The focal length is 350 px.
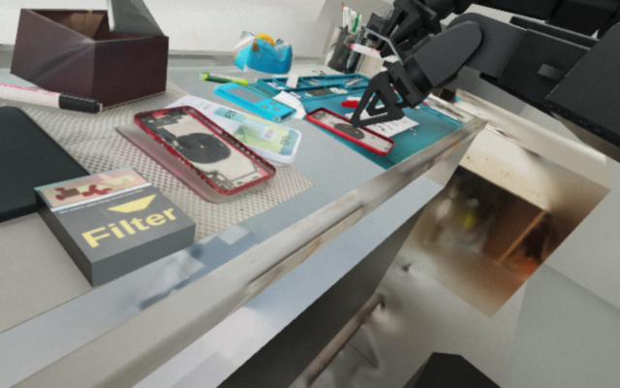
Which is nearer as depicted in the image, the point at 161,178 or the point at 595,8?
the point at 161,178

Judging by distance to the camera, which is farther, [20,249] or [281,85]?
[281,85]

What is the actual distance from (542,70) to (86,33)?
54.5cm

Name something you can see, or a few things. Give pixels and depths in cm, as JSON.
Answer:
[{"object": "blue tape dispenser", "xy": [245, 56], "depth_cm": 65.7}, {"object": "dark grey cigarette pack", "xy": [122, 228], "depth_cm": 23.4}, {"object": "brown box", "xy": [55, 45], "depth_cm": 36.8}, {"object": "black capped marker", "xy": [6, 92], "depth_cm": 34.6}]

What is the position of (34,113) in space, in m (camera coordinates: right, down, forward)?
(-0.280, -0.082, 0.353)

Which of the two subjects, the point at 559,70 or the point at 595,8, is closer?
the point at 559,70

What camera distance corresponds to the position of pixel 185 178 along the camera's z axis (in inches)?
13.40

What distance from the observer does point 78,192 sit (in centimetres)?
24.8

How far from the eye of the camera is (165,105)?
1.495ft

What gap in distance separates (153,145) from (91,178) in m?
0.114

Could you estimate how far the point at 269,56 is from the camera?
2.266 ft

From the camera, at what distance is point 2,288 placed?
0.203 metres

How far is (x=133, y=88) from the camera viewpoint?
428mm

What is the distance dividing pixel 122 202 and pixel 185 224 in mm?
48

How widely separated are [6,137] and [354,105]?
531 mm

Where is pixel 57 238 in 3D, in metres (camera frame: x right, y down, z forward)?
(-0.171, 0.030, 0.236)

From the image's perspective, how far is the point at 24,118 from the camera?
1.057 feet

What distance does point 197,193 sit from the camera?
328 millimetres
